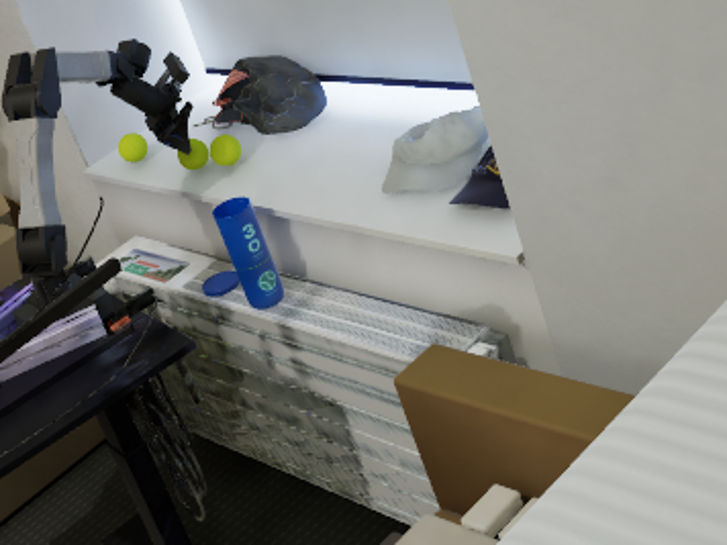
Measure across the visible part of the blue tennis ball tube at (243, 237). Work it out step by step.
Physical size: about 21.6 cm
Opposite edges: (228, 200), (271, 306)
Size in the image = sqrt((271 - 228)^2 + (306 - 200)^2) = 114 px
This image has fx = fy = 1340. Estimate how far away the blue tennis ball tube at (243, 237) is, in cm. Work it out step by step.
Distance = focal length * physical size / size in the image = 1340 * 21.6 / 114 = 253.9 cm
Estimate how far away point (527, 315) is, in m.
2.149
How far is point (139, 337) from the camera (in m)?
2.340
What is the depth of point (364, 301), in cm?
244.2
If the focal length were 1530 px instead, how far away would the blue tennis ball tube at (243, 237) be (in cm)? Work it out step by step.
Distance = focal length * physical size / size in the image = 1530 * 21.6 / 114 = 289.9 cm
